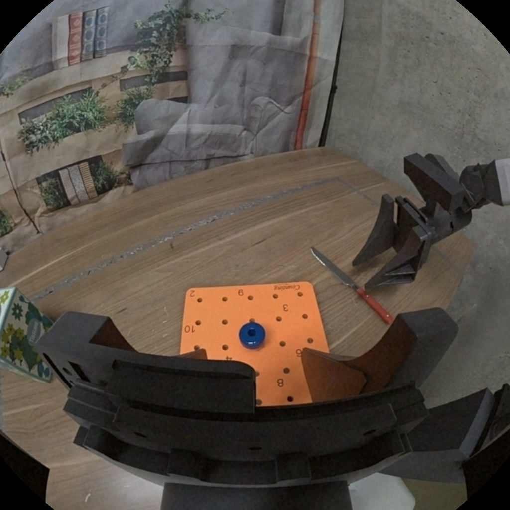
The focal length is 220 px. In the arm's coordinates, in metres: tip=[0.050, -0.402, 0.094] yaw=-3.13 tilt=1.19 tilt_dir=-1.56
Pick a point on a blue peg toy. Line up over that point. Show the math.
Blue peg toy: pixel (249, 333)
Spot straight below the gripper: (253, 385)
Offset right in the image ≈ -0.004 m
Offset up in the image ≈ 0.062 m
Image right, in the arm's axes = (cos(yaw), sin(yaw)) = (cos(-3.13), sin(-3.13)) = (-1.000, -0.012)
Image up, in the arm's axes = (-sin(yaw), cos(yaw)) = (0.012, -1.000)
Move = offset right × image right + offset up × image up = -0.004 × (-1.000, -0.012) + 0.062 × (0.012, -1.000) = (0.005, -0.062) m
New position = tip + move = (0.050, -0.402) + (0.005, -0.062) = (0.055, -0.464) m
Length of the move = √(0.005² + (-0.062)²) = 0.062 m
Lined up to begin with (within 0.02 m)? 0.062 ≥ 0.02, so no
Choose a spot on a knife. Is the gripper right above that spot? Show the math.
Knife: pixel (381, 311)
Spot straight below the gripper: (253, 385)
Offset right in the image ≈ 0.212 m
Offset up in the image ≈ 0.099 m
Image right, in the arm's axes = (cos(yaw), sin(yaw)) = (cos(-3.13), sin(-3.13)) = (-1.000, -0.012)
Image up, in the arm's axes = (-sin(yaw), cos(yaw)) = (0.012, -1.000)
Move = offset right × image right + offset up × image up = 0.212 × (-1.000, -0.012) + 0.099 × (0.012, -1.000) = (-0.211, -0.102) m
New position = tip + move = (0.050, -0.402) + (-0.211, -0.102) = (-0.161, -0.504) m
Length of the move = √((-0.211)² + (-0.102)²) = 0.234 m
Lined up (within 0.02 m)? 0.234 ≥ 0.02, so no
